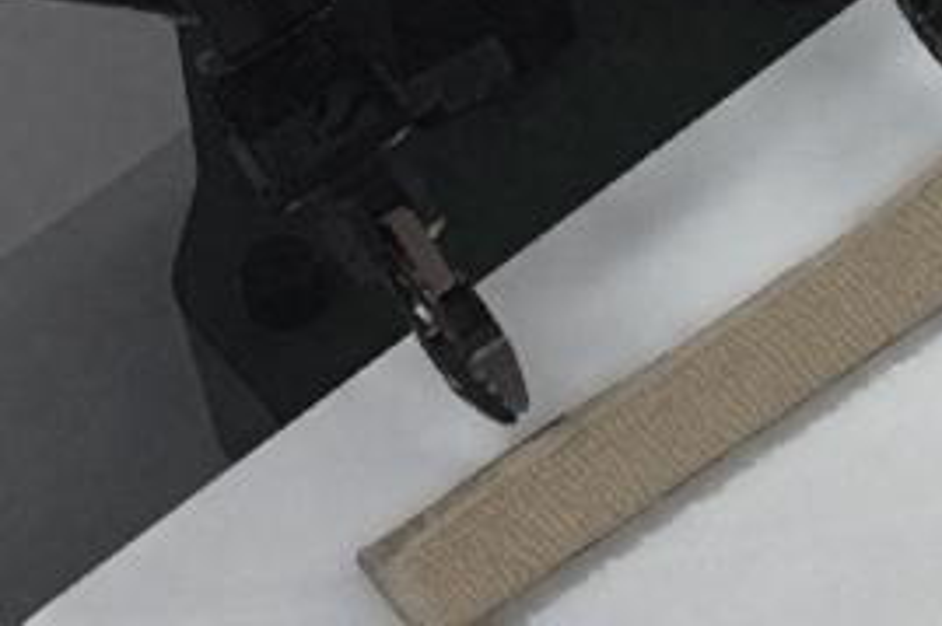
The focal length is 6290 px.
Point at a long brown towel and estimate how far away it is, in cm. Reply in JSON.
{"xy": [817, 306], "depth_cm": 400.2}
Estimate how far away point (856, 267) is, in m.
4.016
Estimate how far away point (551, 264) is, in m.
4.088
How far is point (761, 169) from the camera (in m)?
4.121
